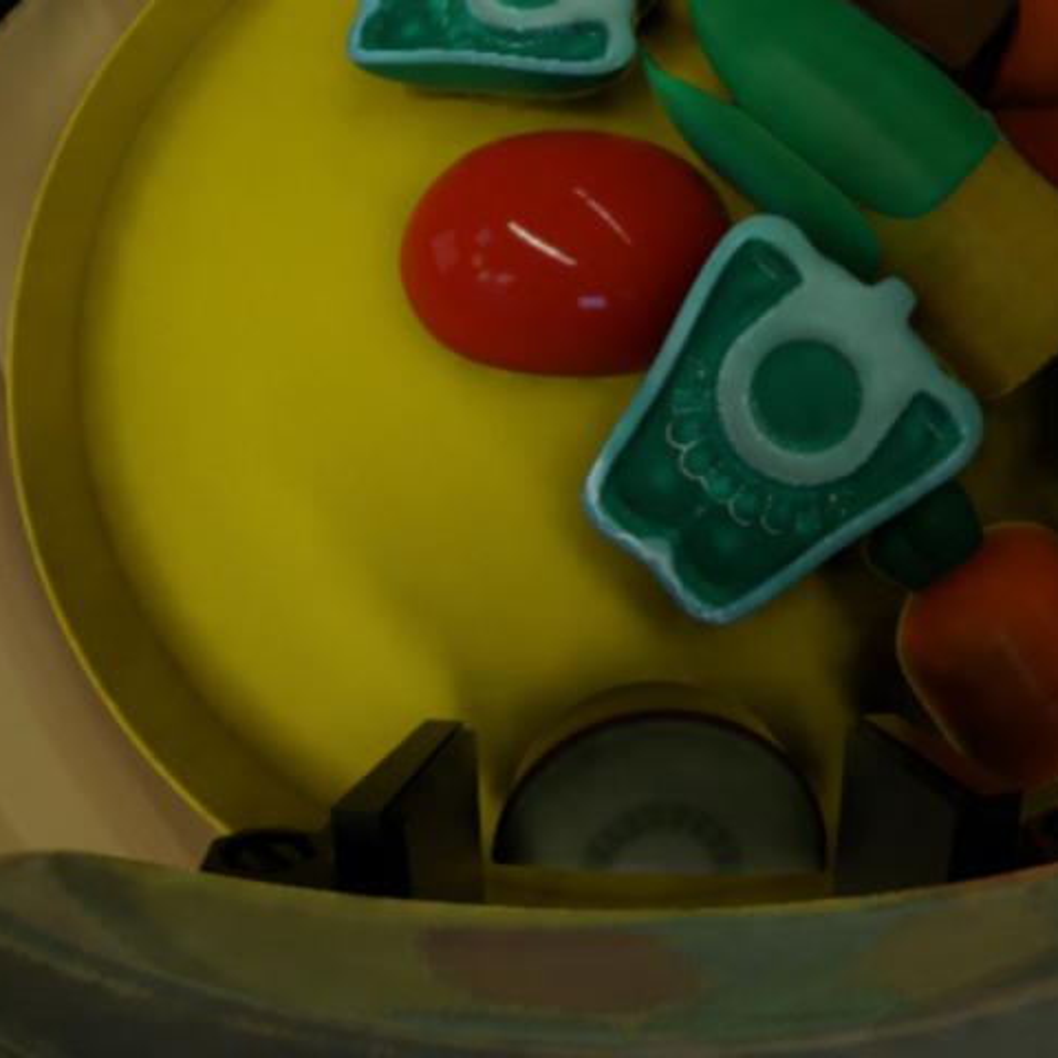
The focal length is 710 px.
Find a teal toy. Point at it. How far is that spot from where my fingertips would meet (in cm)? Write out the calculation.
Where the fingertips would meet: pixel (660, 812), depth ≈ 10.2 cm
Teal toy: pixel (704, 479), depth ≈ 10.3 cm
Forward = object depth − fingertip depth = 10.3 − 10.2 = 0.1 cm
Right of the fingertips ≈ 0.6 cm
Down from the fingertips ≈ -5.1 cm
Straight-line distance = √(forward² + right² + down²) = √(0.1² + 0.6² + (-5.1)²) = 5.1 cm
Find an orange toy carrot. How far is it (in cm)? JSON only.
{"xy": [1037, 622], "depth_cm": 8.4}
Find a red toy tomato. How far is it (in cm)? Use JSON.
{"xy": [613, 254], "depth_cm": 9.7}
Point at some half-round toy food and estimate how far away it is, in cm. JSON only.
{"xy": [728, 772], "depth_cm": 9.5}
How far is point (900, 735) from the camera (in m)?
0.085
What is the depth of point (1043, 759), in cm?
8.5
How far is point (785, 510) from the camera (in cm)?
10.1
